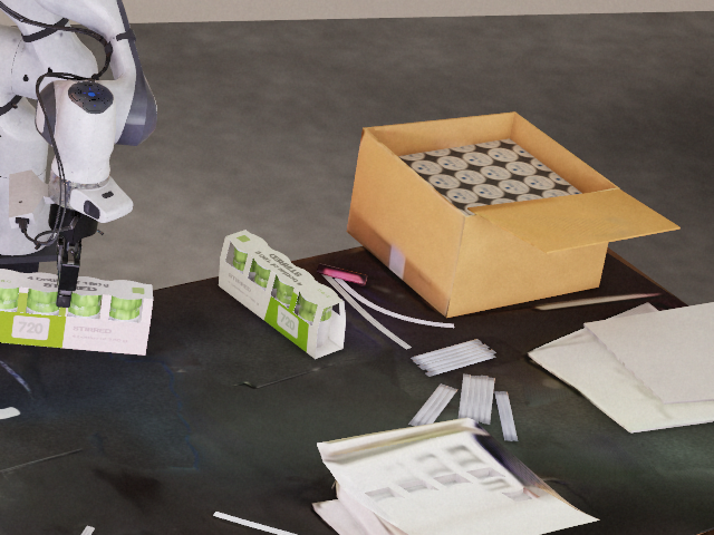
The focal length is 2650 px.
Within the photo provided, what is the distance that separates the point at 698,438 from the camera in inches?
171.65

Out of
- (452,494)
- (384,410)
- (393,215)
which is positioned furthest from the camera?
(393,215)

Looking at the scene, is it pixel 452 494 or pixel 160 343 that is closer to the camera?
pixel 452 494

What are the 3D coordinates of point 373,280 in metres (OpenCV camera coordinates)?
(0.029, 0.023, 4.675)

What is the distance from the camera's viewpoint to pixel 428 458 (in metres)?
4.00

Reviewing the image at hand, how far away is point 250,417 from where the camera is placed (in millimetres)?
4219

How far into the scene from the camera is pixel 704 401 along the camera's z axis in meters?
4.46

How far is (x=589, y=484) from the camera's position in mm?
4189

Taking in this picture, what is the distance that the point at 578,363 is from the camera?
14.796 feet

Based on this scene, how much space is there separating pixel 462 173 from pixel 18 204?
1080 mm

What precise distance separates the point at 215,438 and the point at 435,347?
516 millimetres

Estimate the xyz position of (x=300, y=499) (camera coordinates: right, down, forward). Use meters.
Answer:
(-0.086, 0.355, 4.033)

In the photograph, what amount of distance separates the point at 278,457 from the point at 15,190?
0.59 m

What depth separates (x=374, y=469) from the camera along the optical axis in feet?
12.96

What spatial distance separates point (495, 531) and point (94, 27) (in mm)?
997

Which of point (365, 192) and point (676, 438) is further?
point (365, 192)

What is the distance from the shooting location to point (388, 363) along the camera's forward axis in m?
4.43
